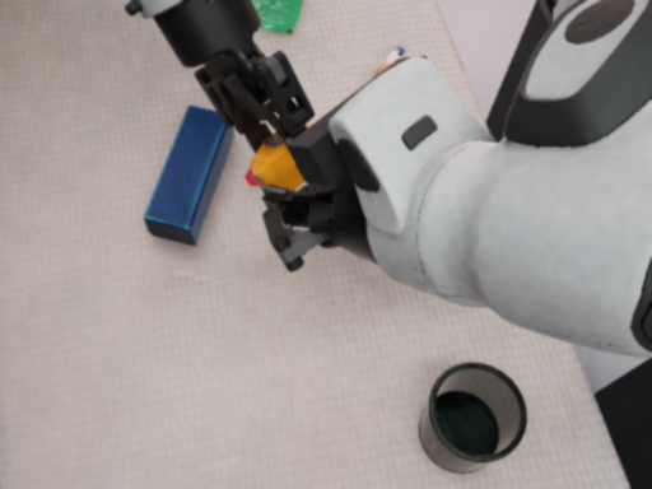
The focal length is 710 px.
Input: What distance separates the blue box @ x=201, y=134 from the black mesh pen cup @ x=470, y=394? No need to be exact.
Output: about 0.41 meters
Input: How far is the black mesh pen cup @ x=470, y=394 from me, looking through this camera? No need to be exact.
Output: about 0.73 meters
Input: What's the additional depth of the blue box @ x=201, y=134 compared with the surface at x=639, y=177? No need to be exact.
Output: about 0.54 meters
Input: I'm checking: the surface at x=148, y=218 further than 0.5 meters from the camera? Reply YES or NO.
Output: YES
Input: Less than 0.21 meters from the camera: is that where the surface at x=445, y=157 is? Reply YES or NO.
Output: NO
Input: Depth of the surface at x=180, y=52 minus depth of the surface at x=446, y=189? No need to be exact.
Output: about 0.21 meters
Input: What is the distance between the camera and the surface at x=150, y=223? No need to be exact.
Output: about 0.77 meters
